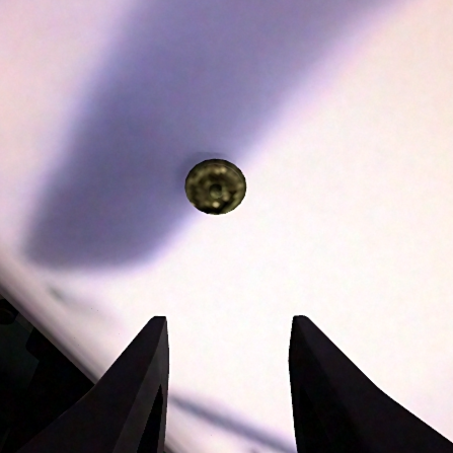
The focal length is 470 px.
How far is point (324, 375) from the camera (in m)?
0.076
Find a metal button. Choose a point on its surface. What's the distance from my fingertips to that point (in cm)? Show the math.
Where the fingertips would meet: pixel (229, 335), depth ≈ 10.8 cm
Metal button: pixel (210, 194), depth ≈ 14.2 cm
Ahead = object depth - fingertip depth = 14.2 - 10.8 = 3.4 cm
Right of the fingertips ≈ -0.5 cm
Down from the fingertips ≈ -3.6 cm
Straight-line distance = √(ahead² + right² + down²) = √(3.4² + (-0.5)² + (-3.6)²) = 5.0 cm
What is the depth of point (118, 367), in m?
0.078
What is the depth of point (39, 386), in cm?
72.0
